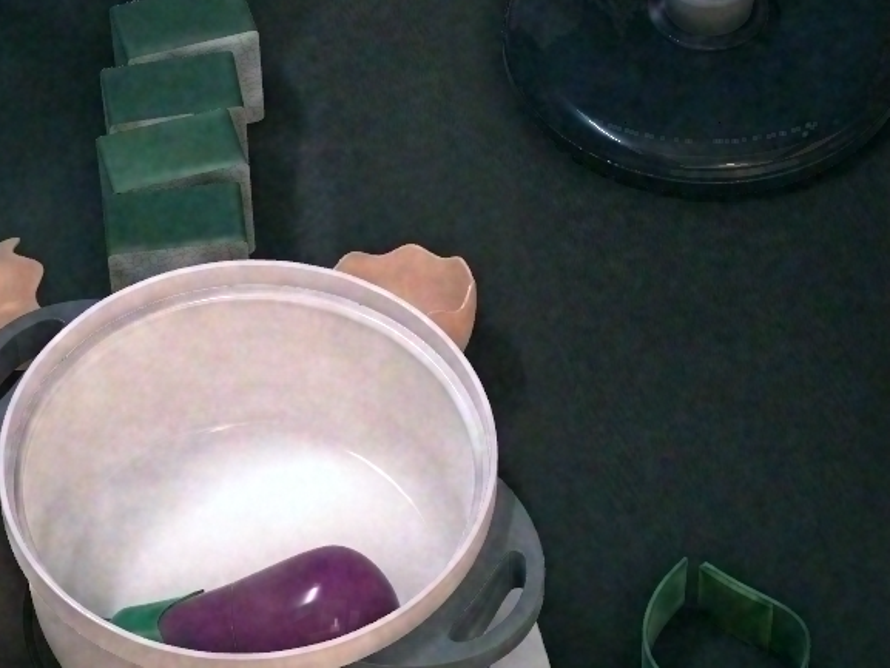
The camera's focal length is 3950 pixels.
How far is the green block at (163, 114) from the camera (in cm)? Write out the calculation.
Physical span ≈ 3.7 cm
Edges: (104, 121), (243, 105)
Span in pixels = √((243 − 104)² + (121 − 105)²) = 140 px
Distance from the camera = focal length × physical span / span in pixels = 3950 × 3.7 / 140 = 104.4 cm
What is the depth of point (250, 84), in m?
1.095
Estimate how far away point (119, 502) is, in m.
0.974
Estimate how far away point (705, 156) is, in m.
1.076
